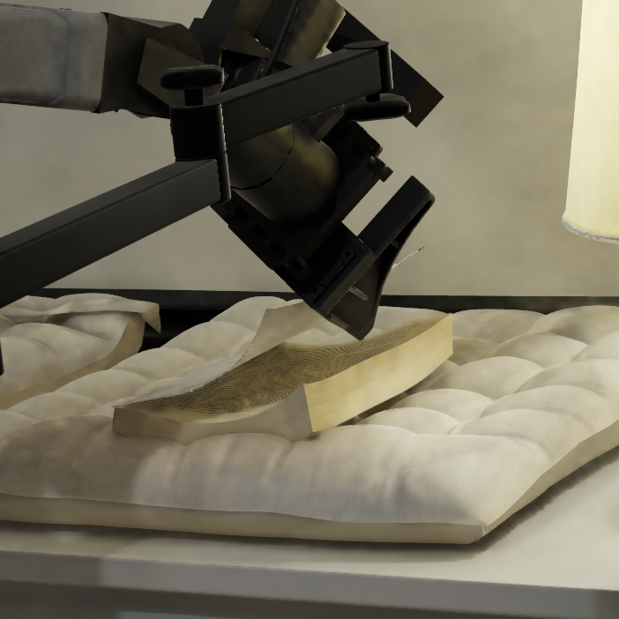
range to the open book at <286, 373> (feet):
6.6
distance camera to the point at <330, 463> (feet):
6.0
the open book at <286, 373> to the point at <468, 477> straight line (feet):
0.7
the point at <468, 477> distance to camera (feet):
5.9
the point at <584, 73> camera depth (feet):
5.8
